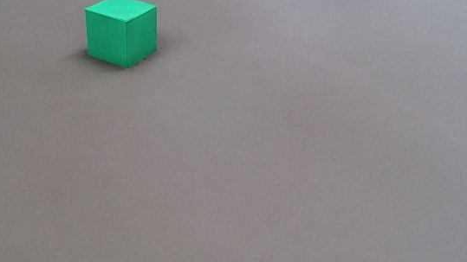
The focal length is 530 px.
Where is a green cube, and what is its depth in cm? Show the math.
Position in the image: (132, 38)
Endpoints: (86, 31), (156, 31)
Size in the image = 156 − 86 = 70 px
Real size ≈ 4.9 cm
Distance from the camera = focal length × real size / size in the image = 530 × 4.9 / 70 = 37.1 cm
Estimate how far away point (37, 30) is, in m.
0.41
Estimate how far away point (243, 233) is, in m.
0.24
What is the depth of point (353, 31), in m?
0.45
